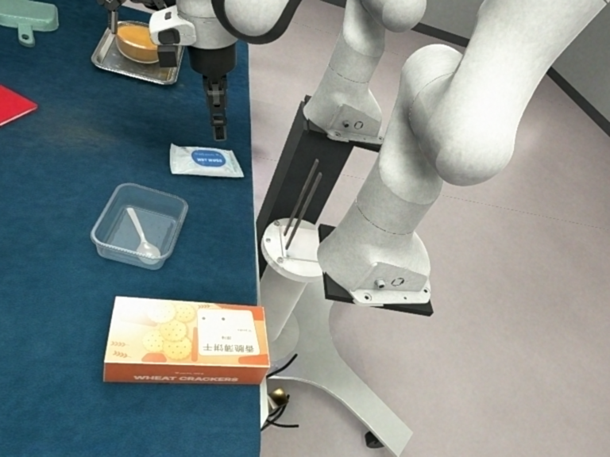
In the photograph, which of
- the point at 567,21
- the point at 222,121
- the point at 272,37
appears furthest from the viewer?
the point at 222,121

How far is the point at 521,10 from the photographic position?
1.656 ft

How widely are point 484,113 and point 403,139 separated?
0.526 feet

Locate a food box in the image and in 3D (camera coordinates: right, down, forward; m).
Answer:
[229, 355], at (-0.096, 0.162, 0.588)

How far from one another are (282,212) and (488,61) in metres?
0.860

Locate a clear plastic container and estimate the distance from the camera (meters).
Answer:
(167,212), 0.780 meters

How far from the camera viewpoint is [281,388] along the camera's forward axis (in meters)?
1.412

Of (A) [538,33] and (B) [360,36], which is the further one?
(B) [360,36]

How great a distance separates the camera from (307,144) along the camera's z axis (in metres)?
1.172

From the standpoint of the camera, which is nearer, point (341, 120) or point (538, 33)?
point (538, 33)

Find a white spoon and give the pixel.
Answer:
(154, 251)

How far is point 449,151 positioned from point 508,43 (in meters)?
0.134

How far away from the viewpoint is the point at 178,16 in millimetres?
662

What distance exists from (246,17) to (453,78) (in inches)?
10.08

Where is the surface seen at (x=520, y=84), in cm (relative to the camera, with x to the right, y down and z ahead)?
(24.9, -16.7, 53.3)

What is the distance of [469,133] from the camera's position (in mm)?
525

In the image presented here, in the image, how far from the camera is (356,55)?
103.3 centimetres

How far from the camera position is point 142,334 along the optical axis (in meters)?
0.569

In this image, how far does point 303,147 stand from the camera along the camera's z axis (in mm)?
1178

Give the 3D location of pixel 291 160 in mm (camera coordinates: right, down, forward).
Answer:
(-36, -178, 1208)
